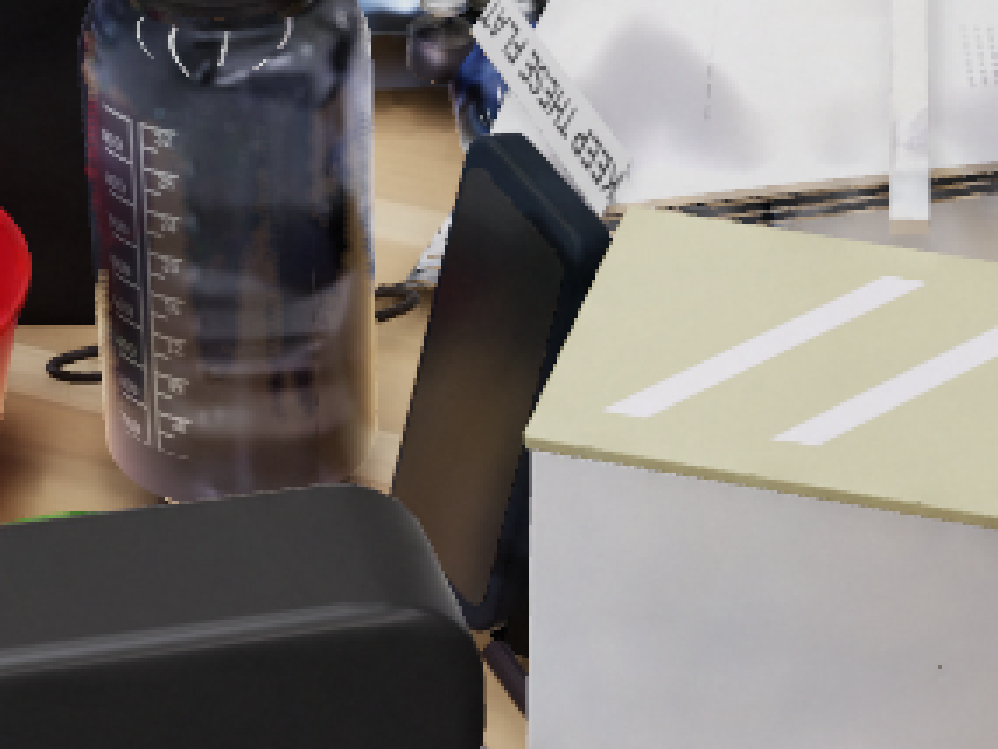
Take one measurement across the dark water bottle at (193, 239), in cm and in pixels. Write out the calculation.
Actual span ≈ 9.0 cm
Opposite edges: (91, 242), (374, 234)
Span in pixels = √((374 − 91)² + (242 − 234)²) = 283 px
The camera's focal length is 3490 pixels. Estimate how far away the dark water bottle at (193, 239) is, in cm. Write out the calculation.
Distance from the camera = focal length × actual span ÷ span in pixels = 3490 × 9.0 ÷ 283 = 111.0 cm
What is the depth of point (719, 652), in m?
0.965
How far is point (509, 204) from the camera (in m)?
1.027
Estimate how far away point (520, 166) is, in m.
1.025
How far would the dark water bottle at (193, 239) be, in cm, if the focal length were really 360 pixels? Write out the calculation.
Distance from the camera = focal length × actual span ÷ span in pixels = 360 × 9.0 ÷ 283 = 11.4 cm
